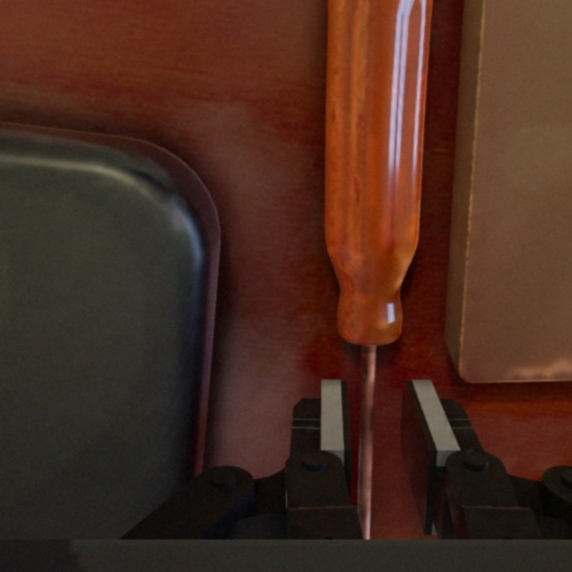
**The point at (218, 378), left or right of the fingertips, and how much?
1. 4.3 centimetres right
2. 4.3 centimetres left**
2. 4.3 centimetres left

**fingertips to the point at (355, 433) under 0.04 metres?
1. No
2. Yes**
2. Yes

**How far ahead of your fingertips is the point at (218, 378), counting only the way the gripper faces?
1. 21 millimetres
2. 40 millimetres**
1. 21 millimetres

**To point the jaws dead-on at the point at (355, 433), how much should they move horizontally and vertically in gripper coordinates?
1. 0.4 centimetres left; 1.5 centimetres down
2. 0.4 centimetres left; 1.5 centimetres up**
1. 0.4 centimetres left; 1.5 centimetres down

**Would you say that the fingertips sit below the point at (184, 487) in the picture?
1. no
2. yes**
1. no

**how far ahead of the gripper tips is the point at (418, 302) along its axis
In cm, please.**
2.1 centimetres.

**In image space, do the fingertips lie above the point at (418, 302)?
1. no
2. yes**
1. no

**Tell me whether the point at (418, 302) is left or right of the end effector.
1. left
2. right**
2. right

